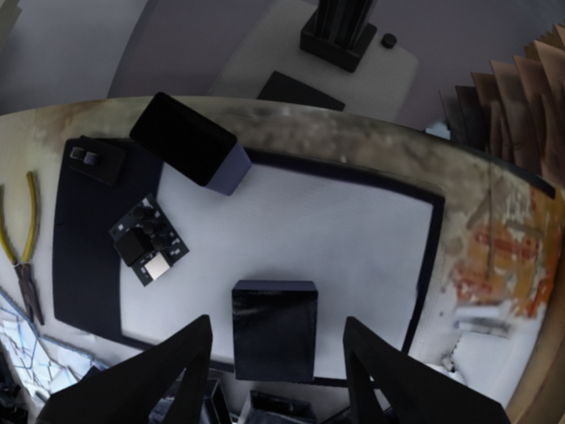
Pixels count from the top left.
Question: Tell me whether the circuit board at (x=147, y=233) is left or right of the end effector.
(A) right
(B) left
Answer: (B)

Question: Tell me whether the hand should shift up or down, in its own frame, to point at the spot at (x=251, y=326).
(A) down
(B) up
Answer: (A)

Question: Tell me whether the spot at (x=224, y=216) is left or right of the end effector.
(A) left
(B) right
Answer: (A)

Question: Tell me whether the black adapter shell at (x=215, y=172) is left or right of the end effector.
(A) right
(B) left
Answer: (B)

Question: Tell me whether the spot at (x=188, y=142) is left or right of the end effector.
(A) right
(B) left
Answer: (B)

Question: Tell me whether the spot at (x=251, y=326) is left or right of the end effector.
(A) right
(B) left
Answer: (B)

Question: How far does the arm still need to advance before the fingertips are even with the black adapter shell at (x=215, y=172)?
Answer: 0.011 m

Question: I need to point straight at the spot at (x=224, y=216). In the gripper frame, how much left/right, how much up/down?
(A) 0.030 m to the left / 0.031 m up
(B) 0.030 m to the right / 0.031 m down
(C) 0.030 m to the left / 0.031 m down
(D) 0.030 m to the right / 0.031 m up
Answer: (A)

